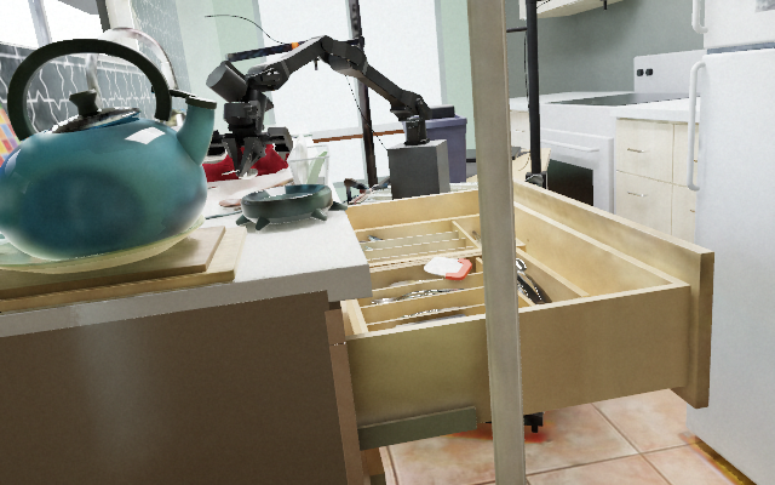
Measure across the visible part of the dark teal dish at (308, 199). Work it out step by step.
Real size ~ 12.5 cm
Opposite edges: (242, 213), (332, 198)
Size in the image = sqrt((332 - 242)**2 + (213 - 198)**2) = 91 px
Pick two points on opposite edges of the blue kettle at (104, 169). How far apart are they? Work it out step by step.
Real size ~ 21.5 cm
Opposite edges: (97, 254), (117, 42)
Size in the image = sqrt((117 - 97)**2 + (254 - 42)**2) = 213 px
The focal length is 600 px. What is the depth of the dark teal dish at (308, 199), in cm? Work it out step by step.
Distance from the camera = focal length * real size / size in the image = 600 * 12.5 / 91 = 82.4 cm
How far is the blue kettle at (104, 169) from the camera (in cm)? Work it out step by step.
Distance from the camera = focal length * real size / size in the image = 600 * 21.5 / 213 = 60.6 cm
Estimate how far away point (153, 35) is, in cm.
276.8
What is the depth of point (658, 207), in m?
2.118
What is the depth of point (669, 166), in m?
2.022
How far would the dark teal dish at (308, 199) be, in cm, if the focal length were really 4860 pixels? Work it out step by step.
Distance from the camera = focal length * real size / size in the image = 4860 * 12.5 / 91 = 667.6 cm
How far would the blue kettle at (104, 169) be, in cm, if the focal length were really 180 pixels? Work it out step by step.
Distance from the camera = focal length * real size / size in the image = 180 * 21.5 / 213 = 18.2 cm
